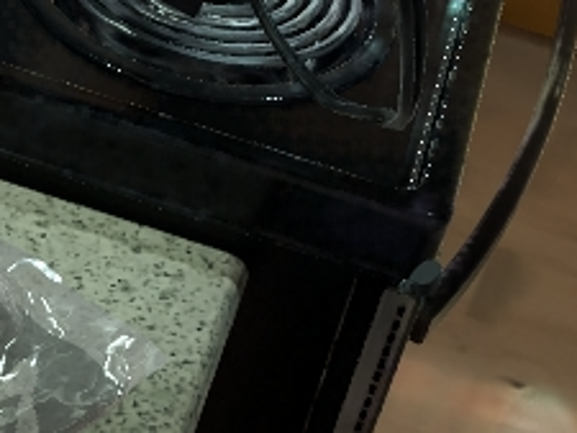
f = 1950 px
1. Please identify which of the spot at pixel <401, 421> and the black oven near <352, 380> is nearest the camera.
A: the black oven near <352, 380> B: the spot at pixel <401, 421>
A
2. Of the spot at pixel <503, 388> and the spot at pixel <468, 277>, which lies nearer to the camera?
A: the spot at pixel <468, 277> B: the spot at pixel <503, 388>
A
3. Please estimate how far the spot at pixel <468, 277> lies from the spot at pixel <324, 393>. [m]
0.1 meters
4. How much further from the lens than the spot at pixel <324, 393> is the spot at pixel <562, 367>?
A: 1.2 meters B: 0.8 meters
A
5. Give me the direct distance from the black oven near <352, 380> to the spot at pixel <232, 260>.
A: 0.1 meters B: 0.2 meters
A
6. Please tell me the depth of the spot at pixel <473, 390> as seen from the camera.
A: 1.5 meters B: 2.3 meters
B
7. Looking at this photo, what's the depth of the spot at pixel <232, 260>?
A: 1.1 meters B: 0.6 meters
A
